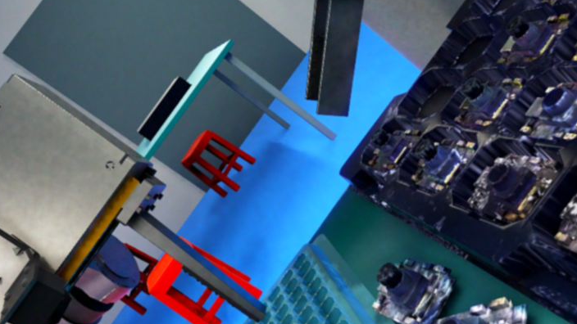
Q: Could you tell me how far apart the loose circuit board at (403,297) and the point at (563,63) really are? Use cm. Leave out the unit.
A: 16.7
Q: In terms of depth, which comes first from the camera: the point at (29,213) or the point at (341,253)?
A: point at (29,213)
Q: whats closer to the camera the point at (15,152) or the point at (383,36)
A: point at (15,152)
